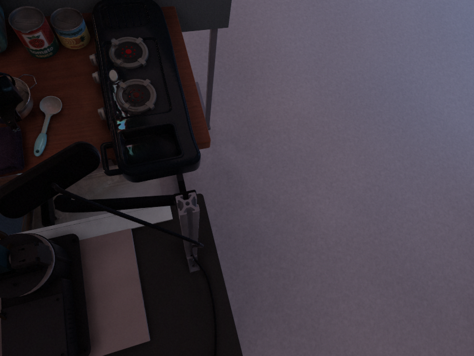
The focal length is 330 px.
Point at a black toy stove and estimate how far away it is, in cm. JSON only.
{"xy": [145, 139], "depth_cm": 68.1}
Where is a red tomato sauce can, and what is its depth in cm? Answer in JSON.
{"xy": [32, 27], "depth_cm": 66.5}
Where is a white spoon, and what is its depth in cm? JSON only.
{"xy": [51, 105], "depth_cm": 68.8}
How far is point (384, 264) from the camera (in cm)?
143.7
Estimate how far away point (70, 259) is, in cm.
57.0
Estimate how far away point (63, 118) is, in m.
0.685
